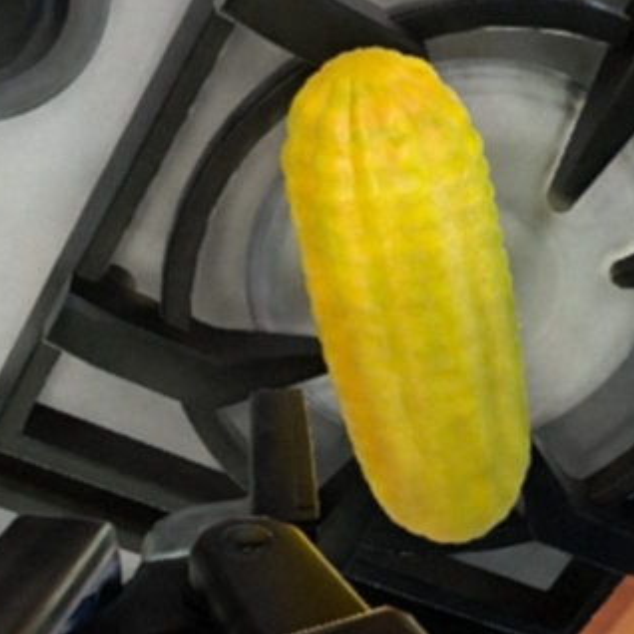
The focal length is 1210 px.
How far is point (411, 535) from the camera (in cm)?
24.0
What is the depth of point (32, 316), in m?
0.221
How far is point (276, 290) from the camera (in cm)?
22.1
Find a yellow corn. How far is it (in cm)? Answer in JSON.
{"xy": [427, 337], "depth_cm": 17.8}
